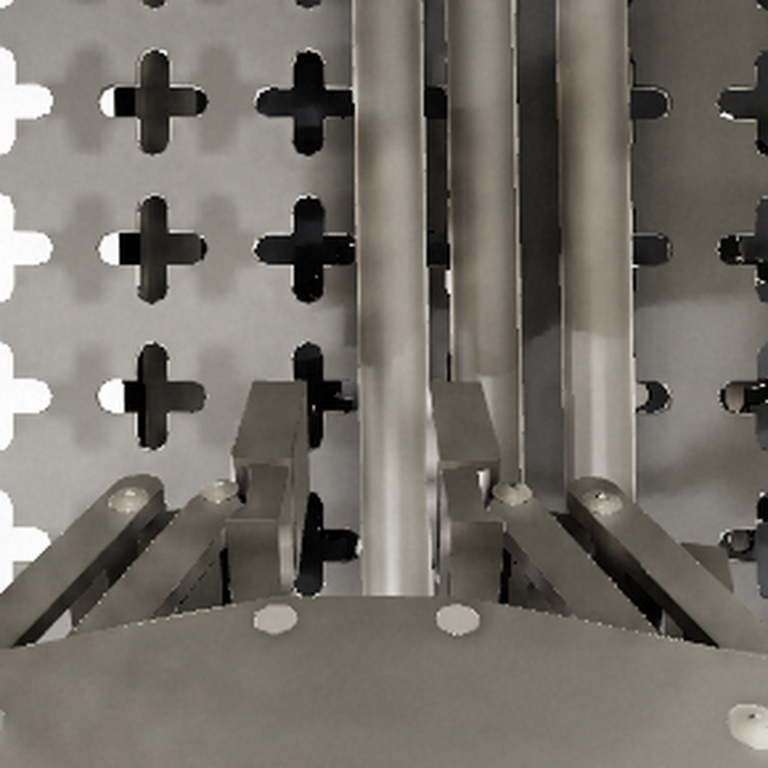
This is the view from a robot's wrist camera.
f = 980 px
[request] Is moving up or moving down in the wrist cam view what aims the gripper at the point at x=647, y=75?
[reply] Up.
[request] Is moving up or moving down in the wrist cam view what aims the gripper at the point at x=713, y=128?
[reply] Up.
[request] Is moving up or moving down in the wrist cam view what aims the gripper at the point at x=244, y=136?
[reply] Up.
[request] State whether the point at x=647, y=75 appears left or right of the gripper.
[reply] Right.
